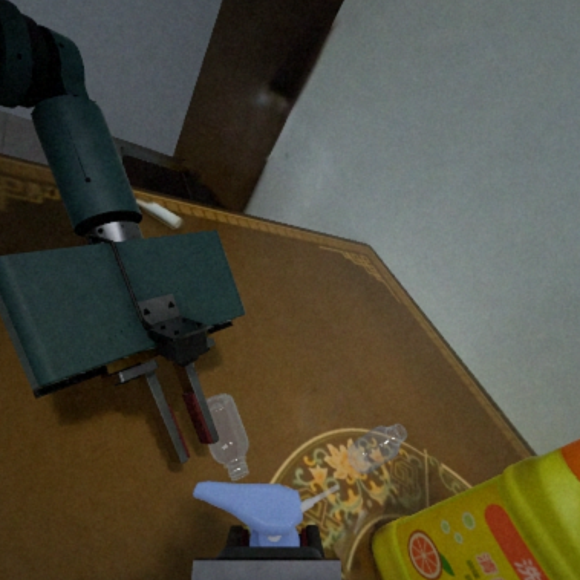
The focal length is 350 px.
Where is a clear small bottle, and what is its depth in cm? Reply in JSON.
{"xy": [387, 443], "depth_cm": 35.9}
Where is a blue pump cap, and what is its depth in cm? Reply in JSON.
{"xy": [279, 528], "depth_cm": 11.5}
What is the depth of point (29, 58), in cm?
21.2
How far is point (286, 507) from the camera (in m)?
0.120
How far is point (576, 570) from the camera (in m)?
0.204
